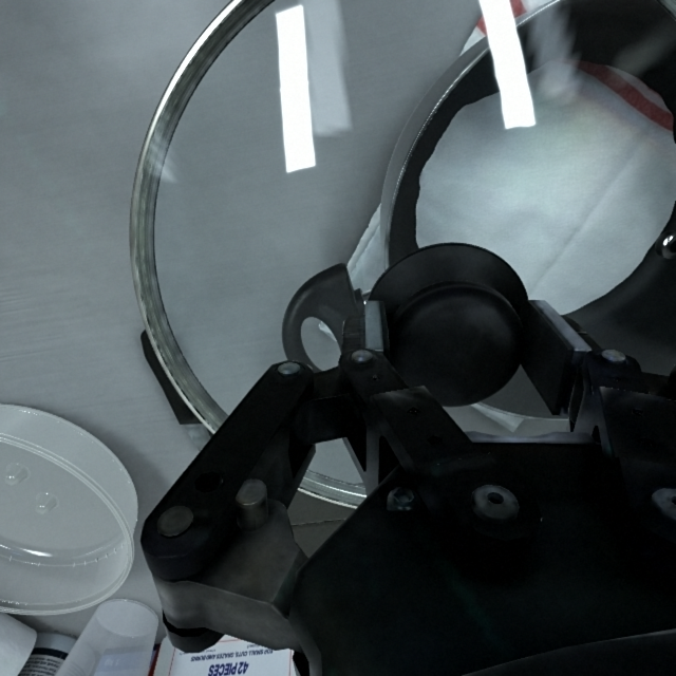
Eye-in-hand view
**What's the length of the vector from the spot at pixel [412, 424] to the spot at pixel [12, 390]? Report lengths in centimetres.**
The straight-line distance between the spot at pixel [412, 424] and the spot at pixel [12, 390] is 48.5cm.

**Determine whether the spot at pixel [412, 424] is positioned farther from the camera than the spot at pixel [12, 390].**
No.

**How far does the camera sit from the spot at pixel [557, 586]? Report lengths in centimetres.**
From where the picture was taken, the spot at pixel [557, 586] is about 6.6cm away.

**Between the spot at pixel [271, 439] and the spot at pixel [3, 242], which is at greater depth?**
Of the spot at pixel [271, 439] and the spot at pixel [3, 242], the one farther from the camera is the spot at pixel [3, 242].

